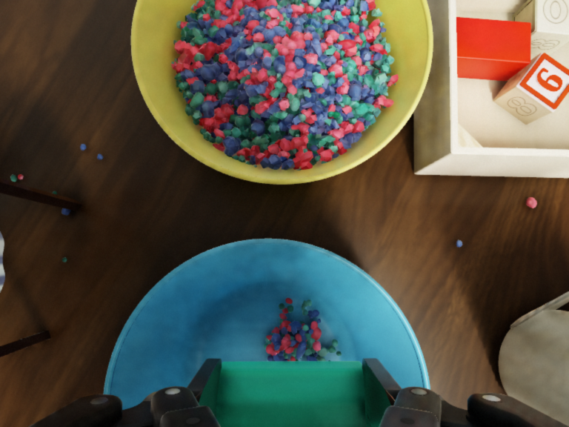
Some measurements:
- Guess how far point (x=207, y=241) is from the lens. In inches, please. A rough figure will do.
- 11 inches.
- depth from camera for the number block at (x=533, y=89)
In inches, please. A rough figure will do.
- 10 inches.
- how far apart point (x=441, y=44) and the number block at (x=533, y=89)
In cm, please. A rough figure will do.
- 7 centimetres.
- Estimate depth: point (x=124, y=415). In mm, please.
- 107 millimetres.
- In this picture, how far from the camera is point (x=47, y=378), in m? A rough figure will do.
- 0.27 metres.
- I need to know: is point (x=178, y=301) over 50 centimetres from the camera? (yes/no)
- No.
